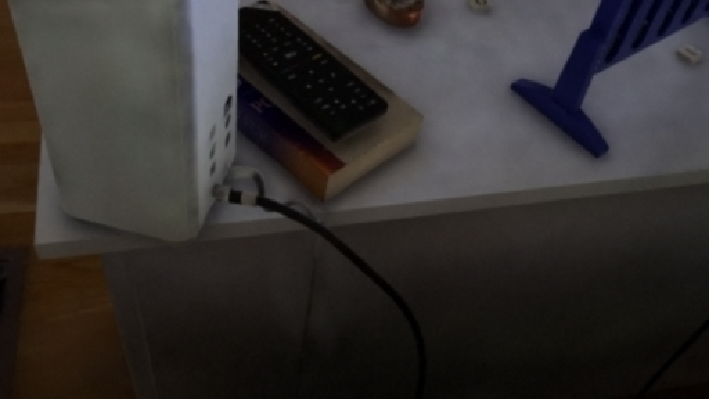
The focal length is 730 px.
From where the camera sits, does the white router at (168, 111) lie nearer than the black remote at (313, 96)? yes
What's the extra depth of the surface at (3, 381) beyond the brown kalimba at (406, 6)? 0.374 metres
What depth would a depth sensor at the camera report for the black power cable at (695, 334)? 0.822 metres
